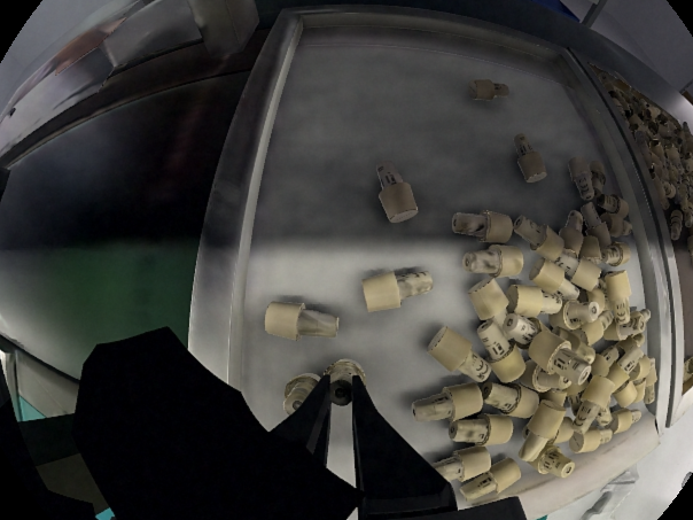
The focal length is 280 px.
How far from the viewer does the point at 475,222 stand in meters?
0.160

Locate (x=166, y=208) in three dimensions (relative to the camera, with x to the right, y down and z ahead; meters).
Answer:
(-0.164, -0.046, 0.213)

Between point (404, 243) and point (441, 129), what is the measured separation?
0.108 metres

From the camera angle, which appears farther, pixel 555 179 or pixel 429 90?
pixel 429 90

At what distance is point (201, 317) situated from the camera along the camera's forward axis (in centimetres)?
14.8

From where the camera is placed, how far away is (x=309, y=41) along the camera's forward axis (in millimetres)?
242

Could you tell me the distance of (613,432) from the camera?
0.386ft

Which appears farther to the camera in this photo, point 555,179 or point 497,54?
point 497,54

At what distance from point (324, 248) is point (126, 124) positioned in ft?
1.077

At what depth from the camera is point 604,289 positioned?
0.145 meters

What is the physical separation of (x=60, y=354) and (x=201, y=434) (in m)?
0.359

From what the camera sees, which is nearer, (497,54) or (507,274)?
(507,274)

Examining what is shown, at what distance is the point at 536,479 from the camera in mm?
115

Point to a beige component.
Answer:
[591, 396]

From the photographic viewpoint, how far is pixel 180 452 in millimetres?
13

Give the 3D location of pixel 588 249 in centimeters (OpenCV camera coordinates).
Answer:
(18.3, -0.7, 15.4)

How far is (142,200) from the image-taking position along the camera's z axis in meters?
0.217

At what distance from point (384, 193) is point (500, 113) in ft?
0.528
